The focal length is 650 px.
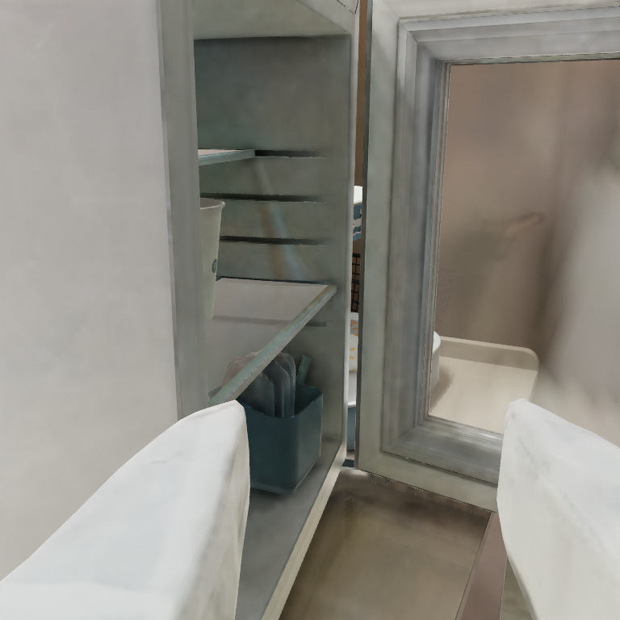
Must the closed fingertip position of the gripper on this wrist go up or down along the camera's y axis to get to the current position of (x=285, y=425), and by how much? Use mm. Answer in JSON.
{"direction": "down", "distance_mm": 74}

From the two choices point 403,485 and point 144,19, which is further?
point 403,485

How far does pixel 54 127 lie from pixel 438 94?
36.7 cm

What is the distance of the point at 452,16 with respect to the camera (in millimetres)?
491

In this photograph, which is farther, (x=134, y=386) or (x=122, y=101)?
(x=134, y=386)

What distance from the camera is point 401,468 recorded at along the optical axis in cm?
61.0

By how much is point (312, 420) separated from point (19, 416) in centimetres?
29.7

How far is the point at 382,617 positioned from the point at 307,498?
10.8cm

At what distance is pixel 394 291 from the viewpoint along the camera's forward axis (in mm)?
571

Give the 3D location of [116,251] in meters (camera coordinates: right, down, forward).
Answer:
(-0.076, -0.023, 0.253)

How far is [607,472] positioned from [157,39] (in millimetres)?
215

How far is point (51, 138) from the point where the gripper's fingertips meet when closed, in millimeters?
213

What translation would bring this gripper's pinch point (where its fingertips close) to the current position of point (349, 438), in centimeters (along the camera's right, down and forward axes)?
(3.9, 12.4, 63.0)

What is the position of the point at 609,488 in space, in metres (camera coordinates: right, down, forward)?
(0.026, 0.016, 0.057)

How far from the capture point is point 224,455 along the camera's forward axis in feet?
0.211

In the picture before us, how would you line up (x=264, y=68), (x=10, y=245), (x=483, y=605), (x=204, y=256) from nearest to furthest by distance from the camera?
1. (x=10, y=245)
2. (x=204, y=256)
3. (x=264, y=68)
4. (x=483, y=605)

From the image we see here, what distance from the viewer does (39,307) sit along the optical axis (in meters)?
0.270

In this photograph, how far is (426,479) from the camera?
0.597 m

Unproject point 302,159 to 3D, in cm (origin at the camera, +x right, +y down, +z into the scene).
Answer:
(-0.7, -13.2, 56.6)

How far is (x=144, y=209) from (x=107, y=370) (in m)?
0.072

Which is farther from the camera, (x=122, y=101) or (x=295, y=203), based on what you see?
(x=295, y=203)

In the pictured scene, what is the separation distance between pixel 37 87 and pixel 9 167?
3.4cm

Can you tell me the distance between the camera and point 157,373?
264 millimetres

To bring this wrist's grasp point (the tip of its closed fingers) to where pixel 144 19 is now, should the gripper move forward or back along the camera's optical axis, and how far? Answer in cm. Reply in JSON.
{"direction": "forward", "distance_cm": 14.4}

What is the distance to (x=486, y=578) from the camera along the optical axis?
42.33 inches

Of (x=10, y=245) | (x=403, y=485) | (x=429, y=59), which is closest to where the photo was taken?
(x=10, y=245)

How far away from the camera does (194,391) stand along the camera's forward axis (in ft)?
0.915
